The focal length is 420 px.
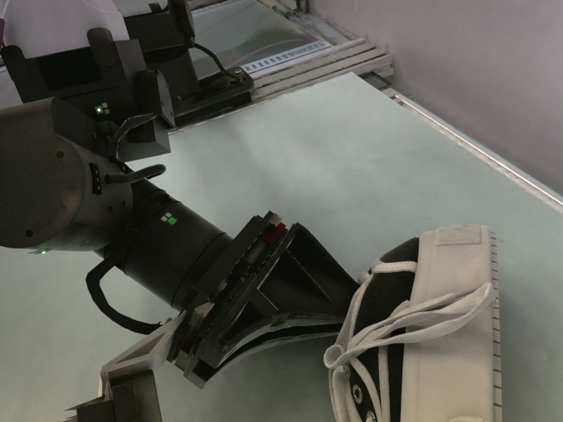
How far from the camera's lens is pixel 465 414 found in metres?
0.16

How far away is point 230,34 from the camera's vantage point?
0.80 m

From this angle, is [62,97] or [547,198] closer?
[62,97]

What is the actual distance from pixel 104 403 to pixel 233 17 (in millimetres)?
838

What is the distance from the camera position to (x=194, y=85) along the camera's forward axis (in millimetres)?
550

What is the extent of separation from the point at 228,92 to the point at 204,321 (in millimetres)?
408

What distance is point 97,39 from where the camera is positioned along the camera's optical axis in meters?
0.24

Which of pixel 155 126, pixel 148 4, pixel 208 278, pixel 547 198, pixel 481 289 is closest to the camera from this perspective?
pixel 481 289

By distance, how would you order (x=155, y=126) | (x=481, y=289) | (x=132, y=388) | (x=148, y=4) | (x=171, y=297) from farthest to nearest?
(x=148, y=4) → (x=155, y=126) → (x=171, y=297) → (x=132, y=388) → (x=481, y=289)

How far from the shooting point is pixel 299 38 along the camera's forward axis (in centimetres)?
72.4

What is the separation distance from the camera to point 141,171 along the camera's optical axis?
0.23m

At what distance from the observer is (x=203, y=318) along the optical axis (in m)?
0.21

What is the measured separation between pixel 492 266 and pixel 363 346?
0.08 m

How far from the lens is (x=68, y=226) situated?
183 millimetres

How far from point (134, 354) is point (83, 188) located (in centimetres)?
8.9

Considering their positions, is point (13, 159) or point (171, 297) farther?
point (171, 297)

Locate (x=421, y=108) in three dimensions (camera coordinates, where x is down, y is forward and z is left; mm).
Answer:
(-130, 531, -177)

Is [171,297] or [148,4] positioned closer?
[171,297]

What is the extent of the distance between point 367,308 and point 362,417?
56 mm

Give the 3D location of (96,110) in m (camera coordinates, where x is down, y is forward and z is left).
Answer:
(-0.062, 0.260, 0.115)

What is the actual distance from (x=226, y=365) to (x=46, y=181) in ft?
0.49

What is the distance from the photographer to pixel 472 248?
9.43 inches

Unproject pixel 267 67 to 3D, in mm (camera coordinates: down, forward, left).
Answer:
(-223, 651, 22)
